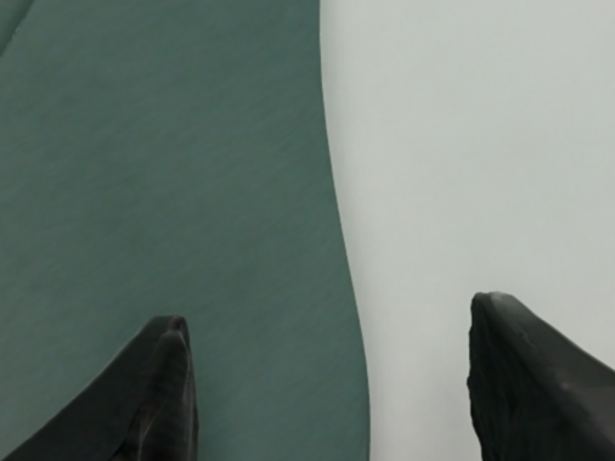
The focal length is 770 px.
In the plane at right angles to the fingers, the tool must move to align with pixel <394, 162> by 0.5in to the right and 0.5in up.
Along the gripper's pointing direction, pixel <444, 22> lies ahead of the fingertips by 2.2in.
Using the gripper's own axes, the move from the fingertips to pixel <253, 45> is 0.6in to the left, 1.5in up and 1.9in forward.
